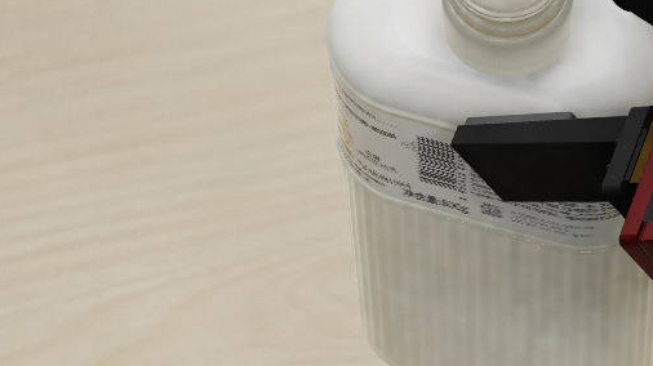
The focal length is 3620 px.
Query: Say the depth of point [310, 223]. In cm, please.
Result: 131 cm
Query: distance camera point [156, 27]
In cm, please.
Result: 135 cm
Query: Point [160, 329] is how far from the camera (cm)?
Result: 129 cm
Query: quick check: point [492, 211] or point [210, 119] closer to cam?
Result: point [492, 211]
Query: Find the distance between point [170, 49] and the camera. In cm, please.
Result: 135 cm
